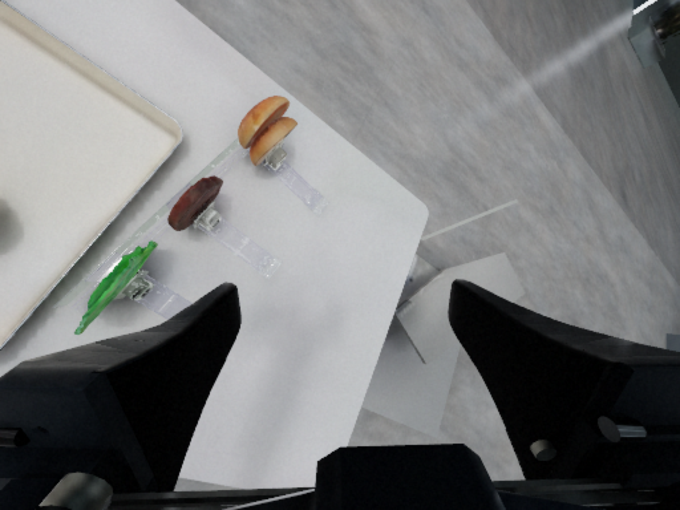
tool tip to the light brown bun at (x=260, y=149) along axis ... 287 millimetres
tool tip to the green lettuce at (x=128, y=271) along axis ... 135 millimetres
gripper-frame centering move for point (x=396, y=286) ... right by 128 millimetres; down by 208 millimetres
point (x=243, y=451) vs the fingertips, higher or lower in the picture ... lower
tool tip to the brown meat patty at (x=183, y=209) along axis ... 196 millimetres
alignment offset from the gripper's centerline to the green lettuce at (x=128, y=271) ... left by 216 millimetres; down by 51 millimetres
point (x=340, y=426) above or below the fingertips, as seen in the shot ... below
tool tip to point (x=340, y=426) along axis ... 185 millimetres
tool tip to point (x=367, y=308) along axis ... 310 millimetres
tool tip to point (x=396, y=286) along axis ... 359 millimetres
